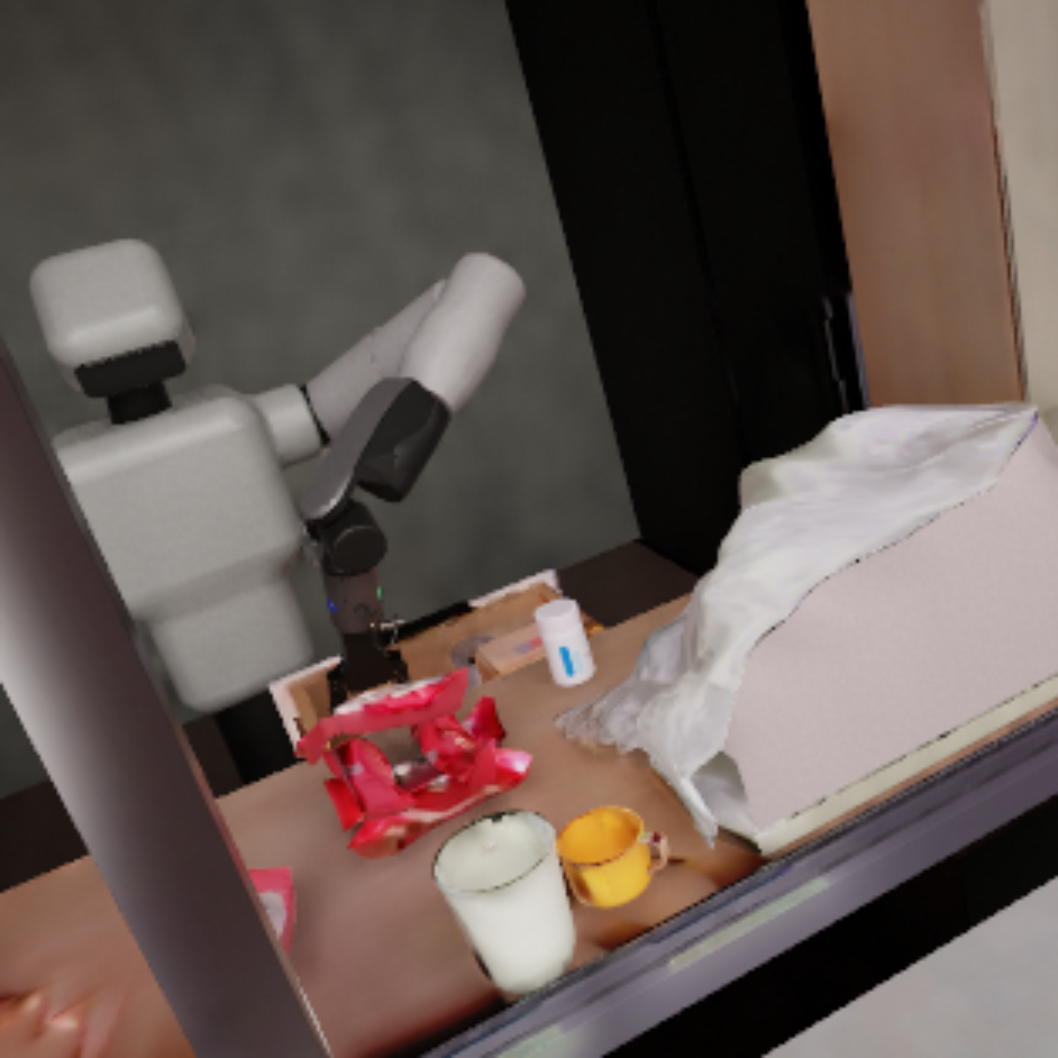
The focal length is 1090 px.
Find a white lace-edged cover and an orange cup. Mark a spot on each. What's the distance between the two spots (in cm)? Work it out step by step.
White lace-edged cover: at (867, 638), depth ≈ 81.5 cm
Orange cup: at (614, 847), depth ≈ 87.3 cm
Offset in the image plane ≈ 25.6 cm
Depth offset = 87.3 − 81.5 = 5.8 cm
Straight-line distance = √(offset in the image plane² + depth offset²) = √(25.6² + 5.8²) = 26.2 cm
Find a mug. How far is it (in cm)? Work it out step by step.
Location: (523, 884)
Edges: (476, 818), (555, 978)
Size in the image = √((555 − 476)² + (978 − 818)²) = 178 px
True size ≈ 12.3 cm
Distance = focal length × true size ÷ size in the image = 1090 × 12.3 ÷ 178 = 75.3 cm
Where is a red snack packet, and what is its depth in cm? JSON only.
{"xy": [459, 766], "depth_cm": 94.8}
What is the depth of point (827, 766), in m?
0.831
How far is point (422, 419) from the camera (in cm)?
117.7
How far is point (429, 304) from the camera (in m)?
1.271
